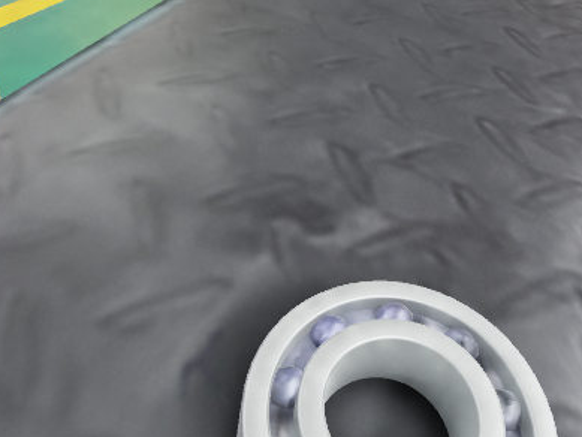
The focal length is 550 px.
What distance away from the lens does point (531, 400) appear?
8.8cm

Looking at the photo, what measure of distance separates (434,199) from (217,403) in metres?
0.079

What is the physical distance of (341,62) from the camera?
0.197m

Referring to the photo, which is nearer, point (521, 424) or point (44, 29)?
point (521, 424)

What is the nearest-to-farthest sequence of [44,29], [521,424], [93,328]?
[521,424] < [93,328] < [44,29]

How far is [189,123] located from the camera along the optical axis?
0.162 metres

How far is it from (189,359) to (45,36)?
65.59 inches

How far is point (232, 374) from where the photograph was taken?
106 mm

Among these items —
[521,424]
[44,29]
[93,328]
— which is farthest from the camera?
[44,29]

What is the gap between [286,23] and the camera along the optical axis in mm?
214

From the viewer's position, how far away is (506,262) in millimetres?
132

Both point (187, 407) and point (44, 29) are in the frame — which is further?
point (44, 29)

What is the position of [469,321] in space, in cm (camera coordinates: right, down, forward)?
(3.3, 1.9, 9.9)

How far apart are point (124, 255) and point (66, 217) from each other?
1.8 cm

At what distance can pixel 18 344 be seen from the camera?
108mm

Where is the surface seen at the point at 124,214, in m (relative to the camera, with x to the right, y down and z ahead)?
(-0.038, -0.001, 0.135)

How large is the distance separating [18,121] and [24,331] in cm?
6.9

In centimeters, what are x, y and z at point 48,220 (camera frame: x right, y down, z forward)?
(-5.4, 0.1, 13.1)

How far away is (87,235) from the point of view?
12.9 centimetres

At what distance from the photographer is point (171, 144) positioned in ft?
0.508

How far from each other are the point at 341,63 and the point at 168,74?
59 millimetres

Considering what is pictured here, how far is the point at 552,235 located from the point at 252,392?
0.096m
